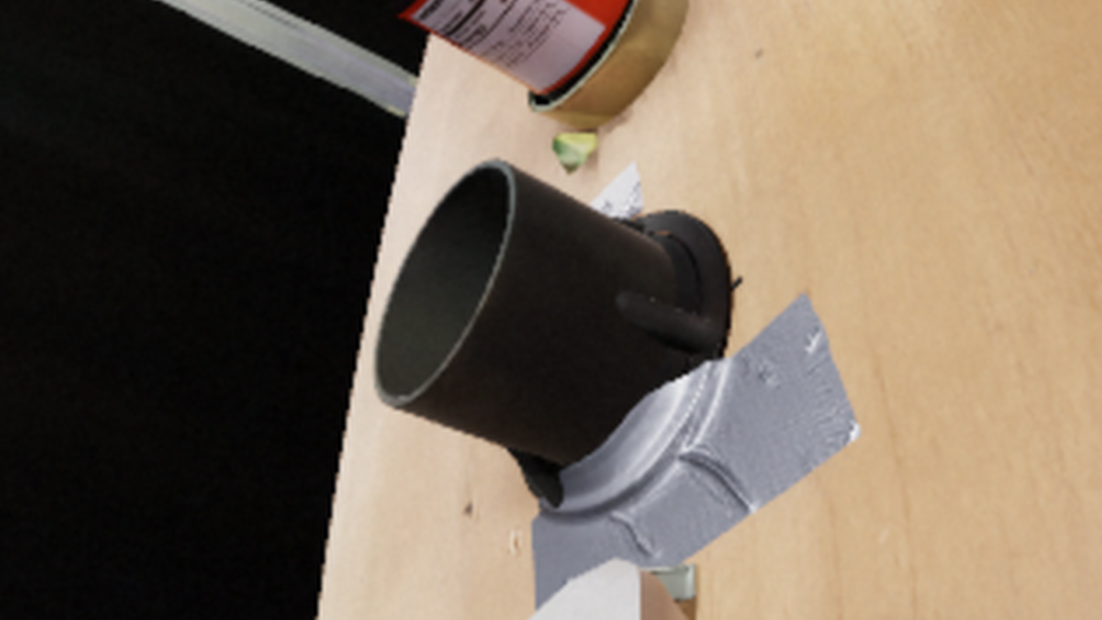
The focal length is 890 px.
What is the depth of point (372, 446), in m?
0.443
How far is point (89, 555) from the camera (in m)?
0.541
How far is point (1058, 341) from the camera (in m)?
0.161
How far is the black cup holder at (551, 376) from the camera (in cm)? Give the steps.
Physical size ~ 7.5 cm
Edges: (481, 437), (618, 217)
Apparent size = sqrt((618 - 481)**2 + (437 - 217)**2) = 259 px
Depth = focal length * physical size / apparent size = 890 * 7.5 / 259 = 25.8 cm
